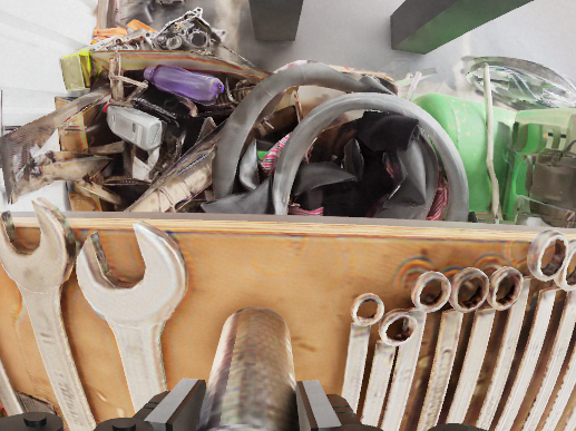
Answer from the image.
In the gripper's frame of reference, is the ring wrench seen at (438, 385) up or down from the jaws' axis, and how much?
1.3 cm down.

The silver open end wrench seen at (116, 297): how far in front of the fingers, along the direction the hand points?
Around 3.0 cm.

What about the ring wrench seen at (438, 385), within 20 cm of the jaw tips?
Yes.

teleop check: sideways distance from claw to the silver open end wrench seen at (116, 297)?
5.6 cm left.

